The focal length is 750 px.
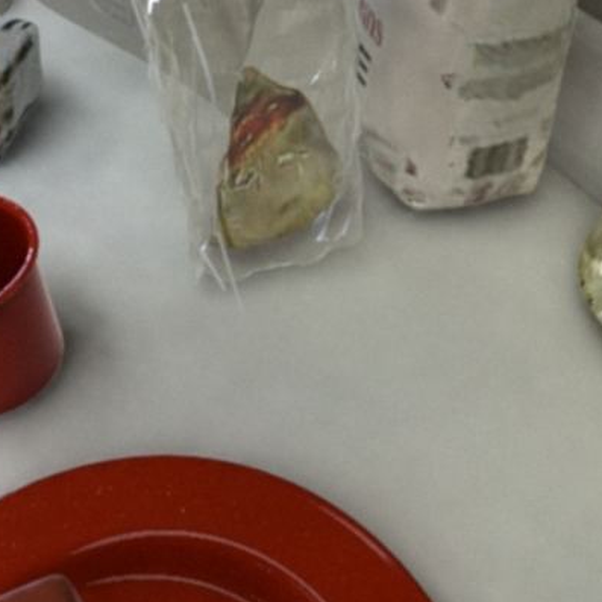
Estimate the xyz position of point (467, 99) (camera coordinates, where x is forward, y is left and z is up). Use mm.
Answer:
(408, -89, 108)

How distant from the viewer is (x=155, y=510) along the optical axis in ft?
1.044

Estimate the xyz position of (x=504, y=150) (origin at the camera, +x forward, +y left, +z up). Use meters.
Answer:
(0.434, -0.116, 0.086)

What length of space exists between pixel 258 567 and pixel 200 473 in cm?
4.8

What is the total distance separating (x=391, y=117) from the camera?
17.01 inches

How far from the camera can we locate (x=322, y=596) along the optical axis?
0.295 metres

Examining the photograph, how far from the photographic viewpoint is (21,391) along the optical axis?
1.207ft

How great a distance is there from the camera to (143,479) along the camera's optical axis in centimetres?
32.6

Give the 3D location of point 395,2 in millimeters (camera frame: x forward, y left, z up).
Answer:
(389, -48, 153)

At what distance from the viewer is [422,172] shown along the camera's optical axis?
1.470 ft

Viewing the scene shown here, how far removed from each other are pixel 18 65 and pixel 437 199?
0.288m

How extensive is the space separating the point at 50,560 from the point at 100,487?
0.036 meters

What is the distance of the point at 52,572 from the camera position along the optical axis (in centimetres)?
30.6

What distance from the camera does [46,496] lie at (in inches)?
12.60

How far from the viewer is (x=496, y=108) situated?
41.3 cm
